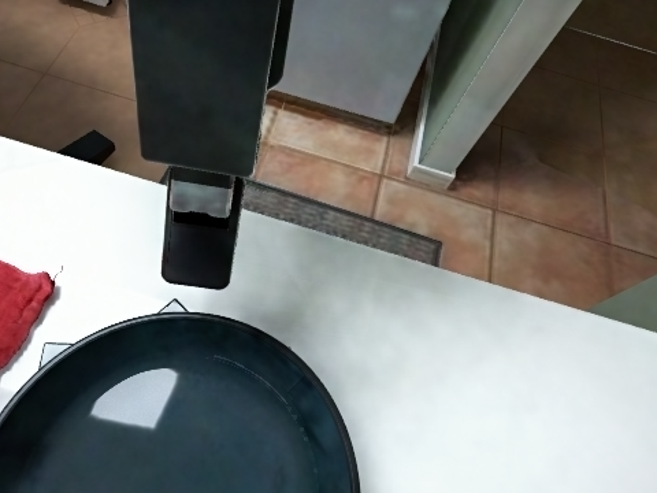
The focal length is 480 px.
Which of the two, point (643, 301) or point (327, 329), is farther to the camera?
point (643, 301)

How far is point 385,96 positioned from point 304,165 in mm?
298

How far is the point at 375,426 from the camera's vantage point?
0.211m

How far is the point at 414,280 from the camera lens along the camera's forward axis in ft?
0.814

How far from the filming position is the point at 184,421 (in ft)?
0.592

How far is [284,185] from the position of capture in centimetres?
136.3

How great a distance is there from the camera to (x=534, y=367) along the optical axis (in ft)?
0.787

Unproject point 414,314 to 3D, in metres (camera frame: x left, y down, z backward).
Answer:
(-0.041, 0.033, -0.239)

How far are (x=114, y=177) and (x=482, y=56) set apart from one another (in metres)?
1.077

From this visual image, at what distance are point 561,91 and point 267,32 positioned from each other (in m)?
1.970

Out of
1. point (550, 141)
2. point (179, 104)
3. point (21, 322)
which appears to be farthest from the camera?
point (550, 141)

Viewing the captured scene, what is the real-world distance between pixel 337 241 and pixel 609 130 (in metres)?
1.820

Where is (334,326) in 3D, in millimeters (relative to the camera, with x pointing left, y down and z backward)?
(-3, 38, -227)

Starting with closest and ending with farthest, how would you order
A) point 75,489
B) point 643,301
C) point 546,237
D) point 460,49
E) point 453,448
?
point 75,489
point 453,448
point 643,301
point 460,49
point 546,237

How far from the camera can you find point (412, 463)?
0.679 feet

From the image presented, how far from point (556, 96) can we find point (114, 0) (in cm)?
156.4

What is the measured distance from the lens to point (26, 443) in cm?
16.0

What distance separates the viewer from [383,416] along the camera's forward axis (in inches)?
8.40

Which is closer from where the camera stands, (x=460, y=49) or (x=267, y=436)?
(x=267, y=436)

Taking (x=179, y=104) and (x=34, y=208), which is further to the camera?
(x=34, y=208)

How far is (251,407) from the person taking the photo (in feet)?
0.618

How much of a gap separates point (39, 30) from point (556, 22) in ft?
4.751

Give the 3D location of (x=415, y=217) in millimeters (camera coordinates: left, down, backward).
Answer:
(-246, -85, -1408)
